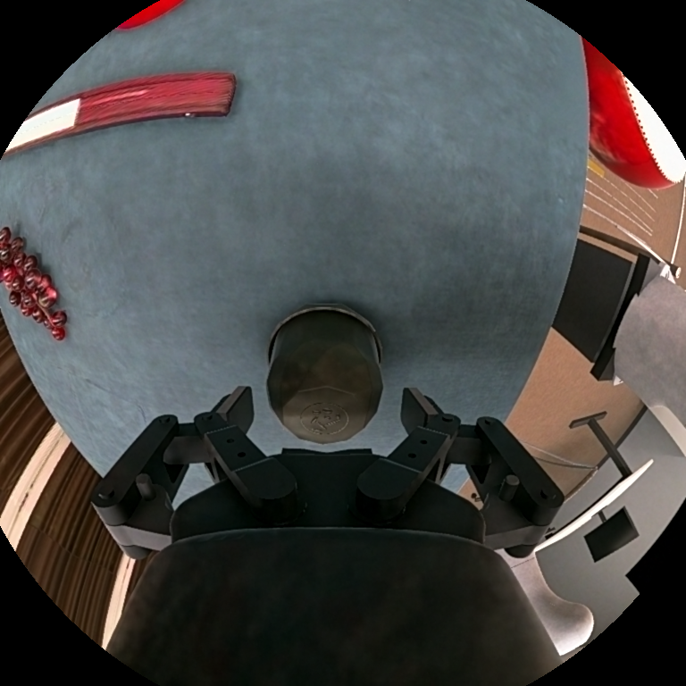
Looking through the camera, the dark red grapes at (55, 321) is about 0.156 m away.
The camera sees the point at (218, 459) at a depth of 0.071 m.
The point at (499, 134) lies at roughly 0.120 m from the camera.
